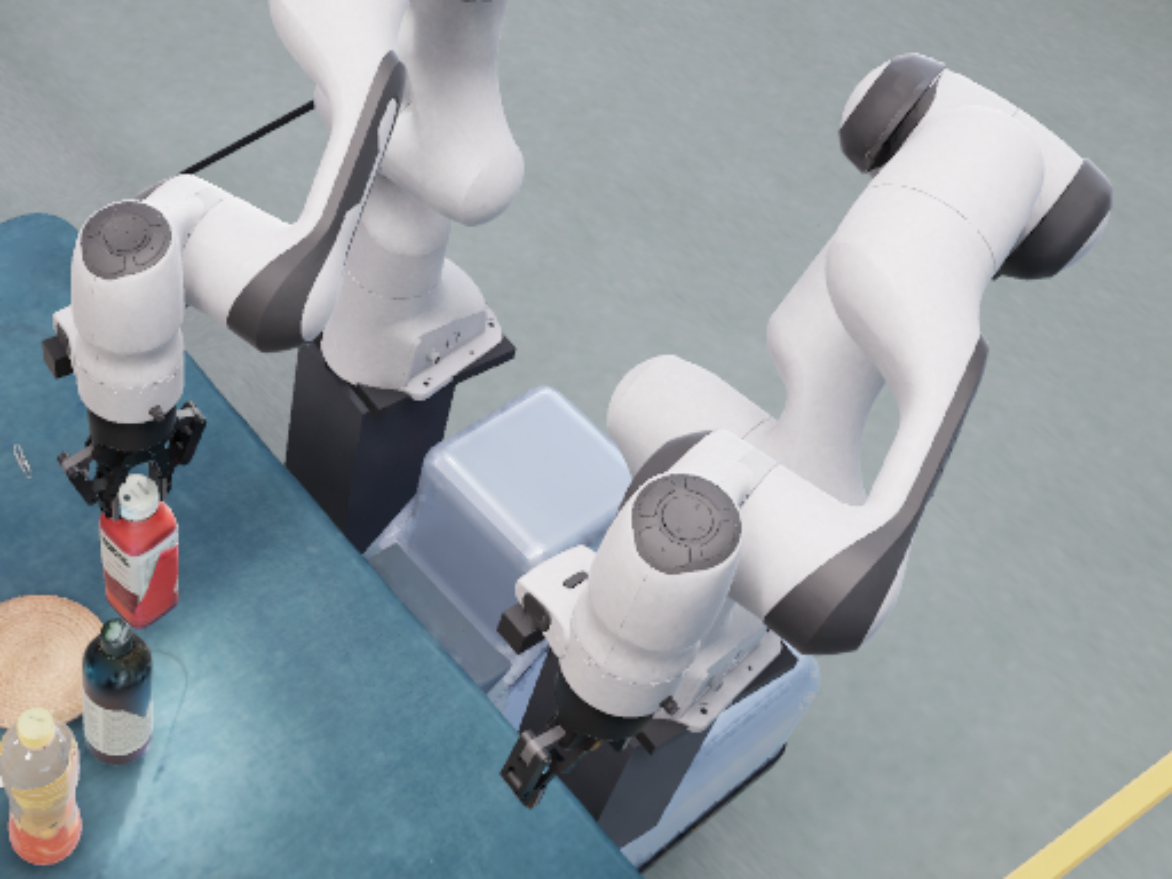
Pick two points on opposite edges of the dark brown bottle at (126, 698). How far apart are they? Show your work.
Physical size ≈ 6.5 cm
Edge pixels: (82, 698), (153, 698)
Size in the image = 153 - 82 = 71 px
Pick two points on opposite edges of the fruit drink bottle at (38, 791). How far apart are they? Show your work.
Physical size ≈ 5.8 cm
Edge pixels: (6, 795), (75, 788)
Size in the image = √((75 - 6)² + (795 - 788)²) = 69 px
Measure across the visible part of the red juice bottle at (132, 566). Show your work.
Physical size ≈ 7.6 cm
Edge pixels: (103, 570), (178, 562)
Size in the image = √((178 - 103)² + (570 - 562)²) = 75 px
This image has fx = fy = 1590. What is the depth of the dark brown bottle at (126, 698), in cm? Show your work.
Distance from the camera = focal length × physical size / size in the image = 1590 × 6.5 / 71 = 145.6 cm
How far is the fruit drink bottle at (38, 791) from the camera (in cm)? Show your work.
Distance from the camera = focal length × physical size / size in the image = 1590 × 5.8 / 69 = 133.7 cm
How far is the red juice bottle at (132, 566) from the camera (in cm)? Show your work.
Distance from the camera = focal length × physical size / size in the image = 1590 × 7.6 / 75 = 161.1 cm
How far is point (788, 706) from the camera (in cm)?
210.1
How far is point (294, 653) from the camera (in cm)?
164.4
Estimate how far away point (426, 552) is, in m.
1.89
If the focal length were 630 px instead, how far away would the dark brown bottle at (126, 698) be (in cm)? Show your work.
Distance from the camera = focal length × physical size / size in the image = 630 × 6.5 / 71 = 57.7 cm
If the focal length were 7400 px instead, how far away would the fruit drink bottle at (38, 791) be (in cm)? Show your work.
Distance from the camera = focal length × physical size / size in the image = 7400 × 5.8 / 69 = 622.0 cm
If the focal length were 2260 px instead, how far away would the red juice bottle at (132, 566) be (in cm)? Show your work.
Distance from the camera = focal length × physical size / size in the image = 2260 × 7.6 / 75 = 229.0 cm
